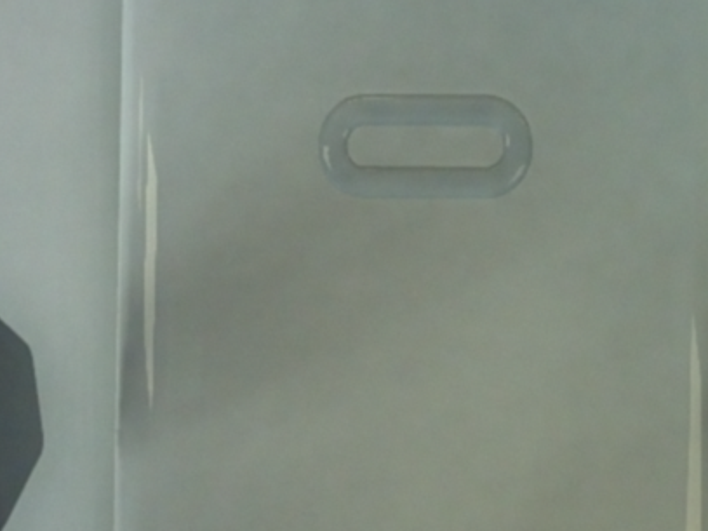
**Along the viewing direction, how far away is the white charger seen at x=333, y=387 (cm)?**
The white charger seen at x=333, y=387 sits about 9.5 cm away.

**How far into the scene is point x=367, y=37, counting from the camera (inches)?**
Its depth is about 3.8 in.

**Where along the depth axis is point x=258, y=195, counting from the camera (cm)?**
I'd estimate 9.6 cm.

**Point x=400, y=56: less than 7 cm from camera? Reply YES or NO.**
NO

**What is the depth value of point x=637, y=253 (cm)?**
9.5 cm.

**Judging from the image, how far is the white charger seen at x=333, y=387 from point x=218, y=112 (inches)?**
Just about 1.1 in.

